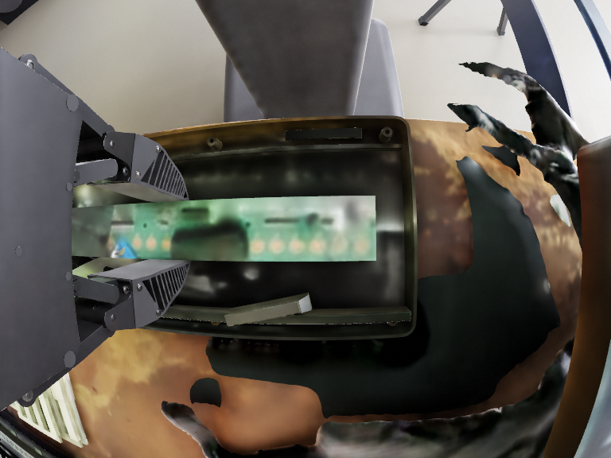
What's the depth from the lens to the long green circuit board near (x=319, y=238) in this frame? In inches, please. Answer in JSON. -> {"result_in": 6.4}
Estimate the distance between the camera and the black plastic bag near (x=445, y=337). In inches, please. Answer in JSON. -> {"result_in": 6.8}
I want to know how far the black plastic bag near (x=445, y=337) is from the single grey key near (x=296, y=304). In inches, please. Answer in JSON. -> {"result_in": 4.0}
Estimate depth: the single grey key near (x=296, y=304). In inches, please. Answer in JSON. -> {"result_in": 6.5}
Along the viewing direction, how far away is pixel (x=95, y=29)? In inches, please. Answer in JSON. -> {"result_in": 41.1}
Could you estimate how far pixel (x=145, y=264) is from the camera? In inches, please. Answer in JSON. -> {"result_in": 5.9}
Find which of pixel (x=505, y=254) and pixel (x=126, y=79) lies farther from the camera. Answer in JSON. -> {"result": "pixel (x=126, y=79)"}
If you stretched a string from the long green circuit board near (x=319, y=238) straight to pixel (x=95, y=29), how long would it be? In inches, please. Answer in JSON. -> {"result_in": 68.5}
